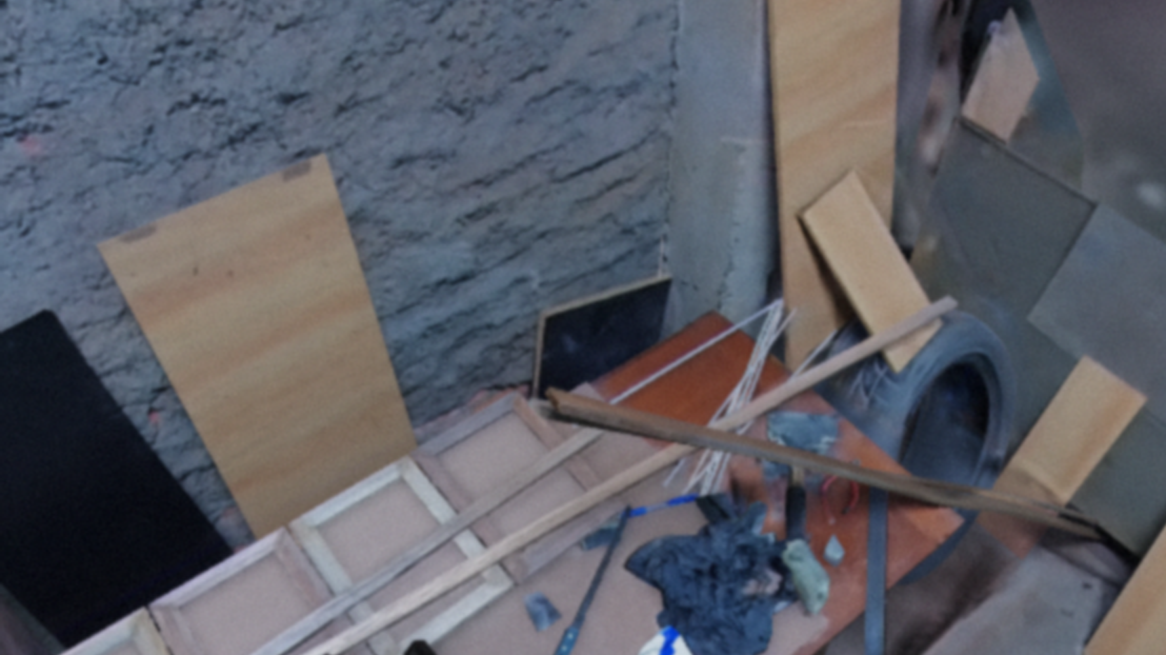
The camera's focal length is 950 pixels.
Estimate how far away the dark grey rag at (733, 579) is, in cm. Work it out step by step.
Physical size ≈ 28.1 cm
Endpoints: (657, 625), (812, 534)
Size in the image = √((812 − 657)² + (625 − 534)²) = 180 px
Depth = focal length × physical size ÷ size in the image = 950 × 28.1 ÷ 180 = 148.3 cm
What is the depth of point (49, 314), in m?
1.29
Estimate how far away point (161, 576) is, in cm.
159.2
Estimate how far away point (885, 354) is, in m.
1.87
